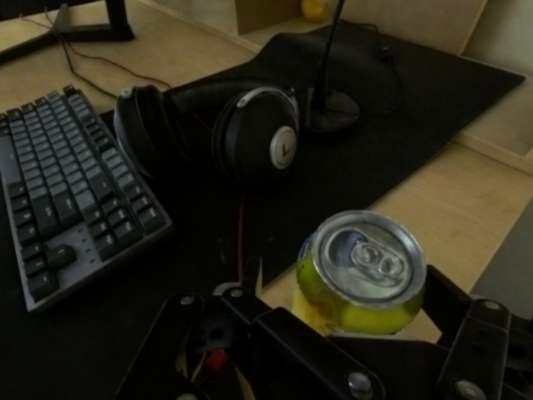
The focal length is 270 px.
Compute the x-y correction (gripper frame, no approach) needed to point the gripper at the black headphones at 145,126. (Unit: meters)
You'd move 0.165 meters left and 0.086 meters up.
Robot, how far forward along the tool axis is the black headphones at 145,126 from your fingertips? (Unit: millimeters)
Around 114 millimeters forward.
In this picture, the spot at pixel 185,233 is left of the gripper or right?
Going by the photo, left.
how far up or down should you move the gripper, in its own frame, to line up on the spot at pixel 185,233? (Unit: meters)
It's 0.022 meters down.
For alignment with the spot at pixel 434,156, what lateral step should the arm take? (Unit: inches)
It comes to 6.7 inches right.
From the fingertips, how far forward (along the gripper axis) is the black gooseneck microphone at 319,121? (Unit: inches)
Looks like 9.7 inches.
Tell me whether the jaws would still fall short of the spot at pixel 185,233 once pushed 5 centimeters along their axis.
Yes
